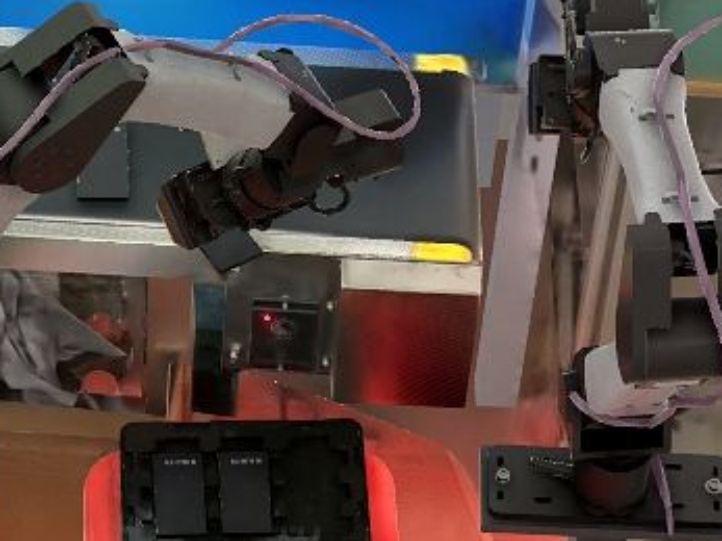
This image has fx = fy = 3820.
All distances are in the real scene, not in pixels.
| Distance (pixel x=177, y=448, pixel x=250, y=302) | 0.17 m |
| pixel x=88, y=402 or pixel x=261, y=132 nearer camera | Pixel x=261, y=132 |
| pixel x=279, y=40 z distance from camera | 3.69 m |
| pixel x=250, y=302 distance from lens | 3.38 m |
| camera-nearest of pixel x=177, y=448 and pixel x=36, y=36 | Pixel x=36, y=36 |
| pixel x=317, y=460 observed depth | 3.45 m |
